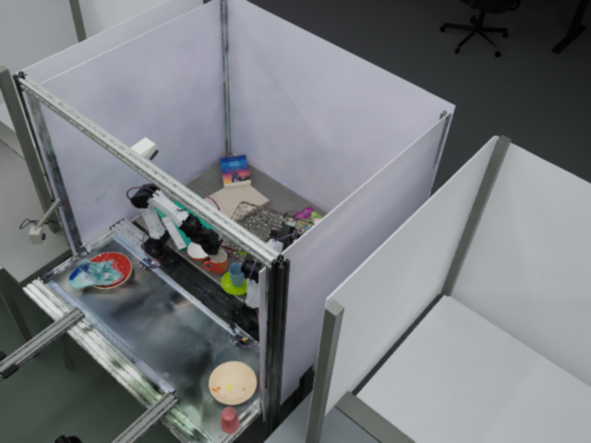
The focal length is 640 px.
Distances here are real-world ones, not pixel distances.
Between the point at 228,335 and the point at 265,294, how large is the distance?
89.2cm

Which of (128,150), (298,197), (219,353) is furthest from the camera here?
(298,197)

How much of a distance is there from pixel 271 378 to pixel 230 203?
122.6 centimetres

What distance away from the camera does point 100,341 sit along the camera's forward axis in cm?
279.2

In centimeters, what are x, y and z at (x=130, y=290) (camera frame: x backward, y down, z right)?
(-298.1, 31.9, -76.3)

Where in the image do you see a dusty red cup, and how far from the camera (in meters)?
[230,422], 2.484 meters

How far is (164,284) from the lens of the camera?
3.012m

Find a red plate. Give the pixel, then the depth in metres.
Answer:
[125,264], 3.056 metres

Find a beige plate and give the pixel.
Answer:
(229,383)

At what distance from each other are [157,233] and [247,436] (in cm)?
117.8

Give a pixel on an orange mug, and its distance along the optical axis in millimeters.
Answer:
(217, 263), 2985 millimeters

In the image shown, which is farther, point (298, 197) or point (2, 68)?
point (298, 197)

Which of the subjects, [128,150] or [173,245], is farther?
[173,245]

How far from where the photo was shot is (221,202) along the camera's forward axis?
11.074ft

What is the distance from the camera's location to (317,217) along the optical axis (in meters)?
3.316

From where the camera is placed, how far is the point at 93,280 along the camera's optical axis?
294.4cm

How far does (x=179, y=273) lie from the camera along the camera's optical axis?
3.058m

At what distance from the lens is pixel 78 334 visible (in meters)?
2.811

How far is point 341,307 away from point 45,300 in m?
1.678

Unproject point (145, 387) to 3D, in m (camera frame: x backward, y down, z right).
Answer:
(-2.659, 0.685, -0.620)

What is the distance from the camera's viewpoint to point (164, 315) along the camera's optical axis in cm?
289.9
